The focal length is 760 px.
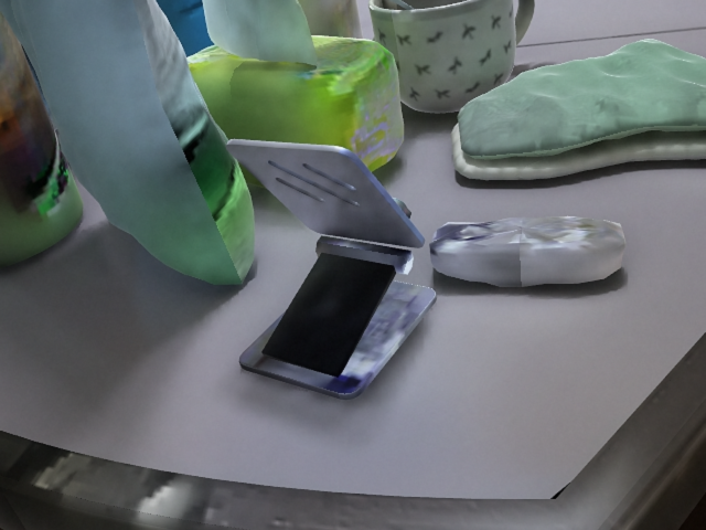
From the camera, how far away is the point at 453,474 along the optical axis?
0.755 feet

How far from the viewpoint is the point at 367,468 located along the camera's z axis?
0.238 meters

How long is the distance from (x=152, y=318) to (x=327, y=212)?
3.96 inches

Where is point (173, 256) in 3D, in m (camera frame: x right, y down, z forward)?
(-0.078, -0.004, 0.329)

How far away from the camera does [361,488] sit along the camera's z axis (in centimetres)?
23.2

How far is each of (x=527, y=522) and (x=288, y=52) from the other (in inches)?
9.90

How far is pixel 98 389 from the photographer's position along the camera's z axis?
299mm

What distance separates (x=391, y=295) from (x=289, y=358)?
0.174 ft

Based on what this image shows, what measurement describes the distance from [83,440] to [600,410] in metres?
0.180

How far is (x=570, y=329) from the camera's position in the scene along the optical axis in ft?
0.907

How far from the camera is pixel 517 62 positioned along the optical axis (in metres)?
0.524

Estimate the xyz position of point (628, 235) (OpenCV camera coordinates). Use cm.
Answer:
(11.6, -1.2, 32.1)

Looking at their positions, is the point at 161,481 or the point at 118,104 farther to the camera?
the point at 118,104

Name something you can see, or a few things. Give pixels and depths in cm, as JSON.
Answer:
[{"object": "small packet", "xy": [517, 261], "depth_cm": 29.7}, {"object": "phone stand", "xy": [340, 332], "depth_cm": 28.2}, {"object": "green cloth", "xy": [555, 139], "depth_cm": 36.4}, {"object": "thin package", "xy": [182, 205], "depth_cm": 31.4}]

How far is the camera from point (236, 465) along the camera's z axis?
0.821ft

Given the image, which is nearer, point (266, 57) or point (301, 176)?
point (301, 176)

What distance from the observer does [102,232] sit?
41.8 centimetres
